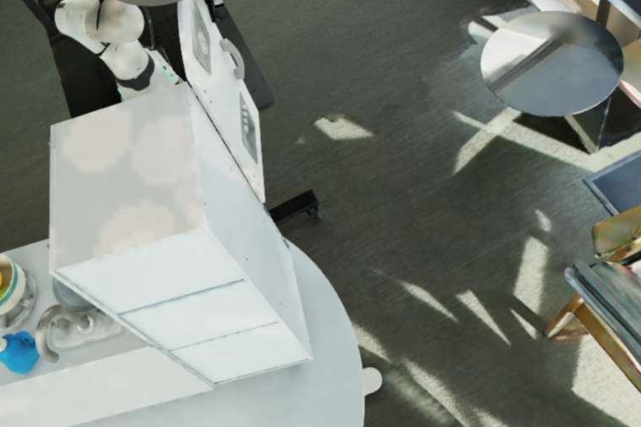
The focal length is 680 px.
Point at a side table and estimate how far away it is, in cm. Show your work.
Position in the image: (568, 51)
Edge pixels: (494, 33), (609, 94)
Span in the image = sqrt((609 - 494)^2 + (94 - 33)^2) = 130 px
Real span: about 44.2 cm
Depth = focal length * real span / span in the image = 680 * 44.2 / 130 = 231.2 cm
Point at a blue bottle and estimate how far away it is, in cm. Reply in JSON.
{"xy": [18, 353], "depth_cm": 131.7}
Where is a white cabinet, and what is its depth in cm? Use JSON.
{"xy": [144, 245], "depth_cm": 101.0}
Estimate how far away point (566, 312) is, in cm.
211.5
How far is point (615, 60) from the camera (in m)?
2.264
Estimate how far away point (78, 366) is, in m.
1.351
